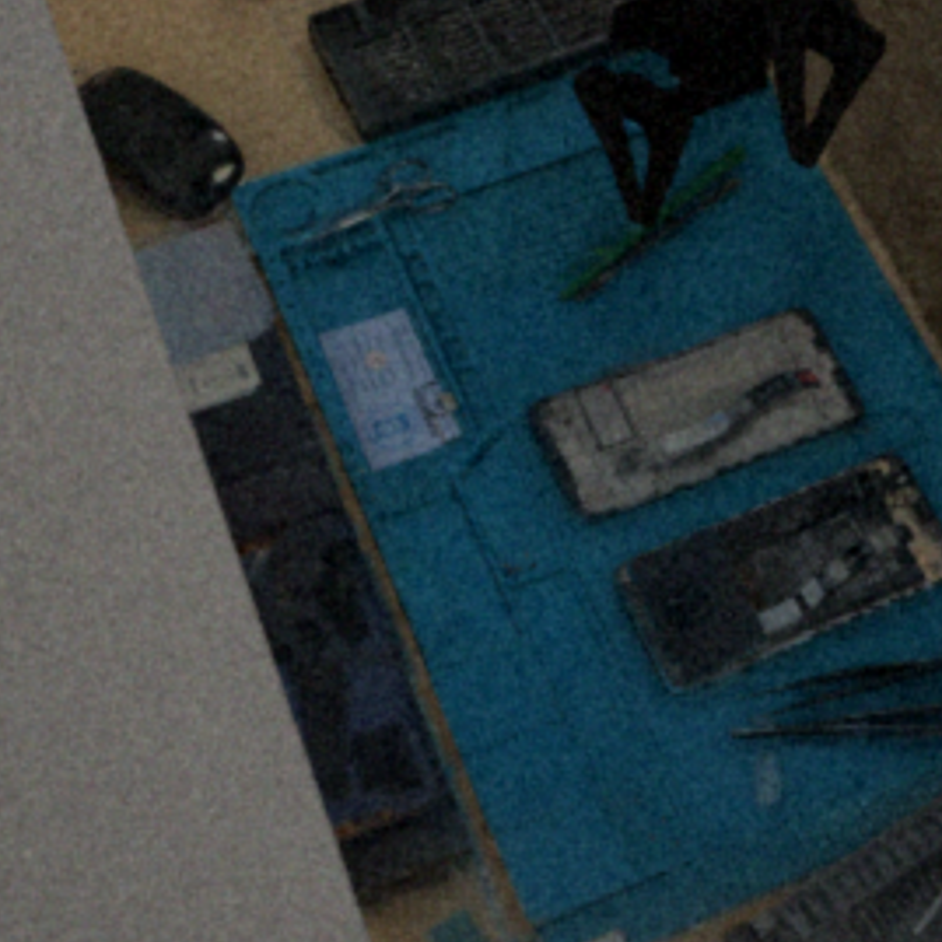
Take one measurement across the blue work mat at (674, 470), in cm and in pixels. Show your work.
Actual size ≈ 30.2 cm
Edges: (392, 586), (935, 364)
Apparent size = √((935 − 392)² + (586 − 364)²) = 587 px
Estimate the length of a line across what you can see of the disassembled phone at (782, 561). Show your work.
Actual size ≈ 7.6 cm
Edges: (758, 504), (817, 640)
Apparent size = √((817 − 758)² + (640 − 504)²) = 148 px
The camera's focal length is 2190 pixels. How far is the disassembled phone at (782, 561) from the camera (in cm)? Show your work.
Depth = focal length × actual size ÷ apparent size = 2190 × 7.6 ÷ 148 = 112.5 cm
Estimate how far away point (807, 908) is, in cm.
97.3
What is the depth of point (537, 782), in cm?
99.8
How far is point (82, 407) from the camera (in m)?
0.501
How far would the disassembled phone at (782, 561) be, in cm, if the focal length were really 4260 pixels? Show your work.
Depth = focal length × actual size ÷ apparent size = 4260 × 7.6 ÷ 148 = 218.8 cm
